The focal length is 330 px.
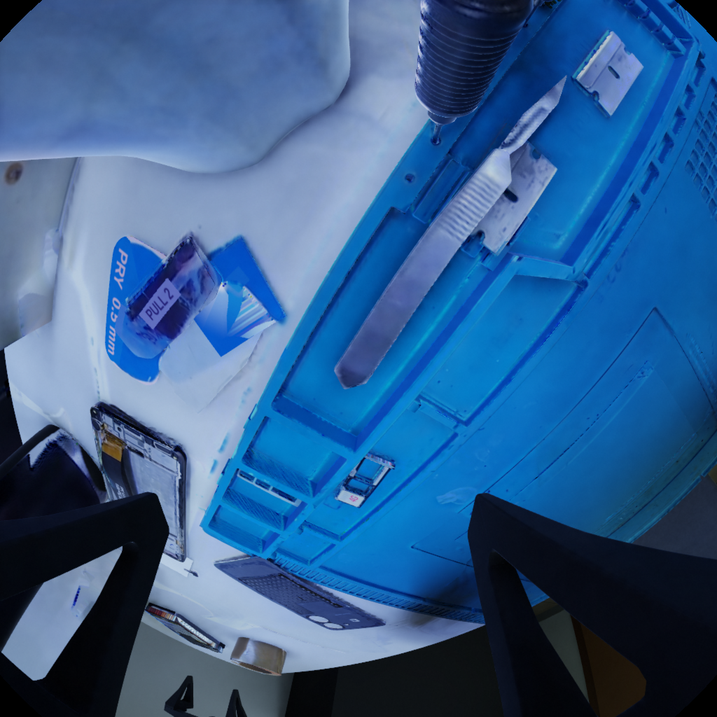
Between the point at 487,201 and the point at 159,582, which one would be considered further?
the point at 159,582

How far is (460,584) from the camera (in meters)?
0.203

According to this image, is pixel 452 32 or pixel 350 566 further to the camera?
pixel 350 566

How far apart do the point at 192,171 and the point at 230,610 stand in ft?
1.414

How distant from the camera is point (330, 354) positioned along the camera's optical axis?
12.9 cm

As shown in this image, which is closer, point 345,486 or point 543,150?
point 543,150

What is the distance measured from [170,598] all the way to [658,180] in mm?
606

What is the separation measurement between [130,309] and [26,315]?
7.8 centimetres

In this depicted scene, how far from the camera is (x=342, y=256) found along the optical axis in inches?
3.99

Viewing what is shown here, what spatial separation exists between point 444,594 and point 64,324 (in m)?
0.331

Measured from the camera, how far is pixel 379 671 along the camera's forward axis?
905 mm

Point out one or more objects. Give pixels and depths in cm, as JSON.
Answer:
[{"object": "phone back cover", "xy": [272, 580], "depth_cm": 21.9}, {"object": "brown tape roll", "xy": [249, 650], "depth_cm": 32.8}, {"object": "razor blade", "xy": [596, 75], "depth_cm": 6.5}, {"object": "blue card", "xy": [246, 300], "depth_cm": 12.2}]

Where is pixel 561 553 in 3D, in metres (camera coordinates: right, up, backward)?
(0.029, -0.028, -0.035)

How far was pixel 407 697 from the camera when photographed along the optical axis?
2.728ft

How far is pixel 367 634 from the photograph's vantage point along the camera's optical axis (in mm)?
278

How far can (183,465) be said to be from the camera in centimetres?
16.4

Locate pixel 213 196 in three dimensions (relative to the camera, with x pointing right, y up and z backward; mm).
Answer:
(-55, 62, -107)

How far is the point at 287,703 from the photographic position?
2.964 ft
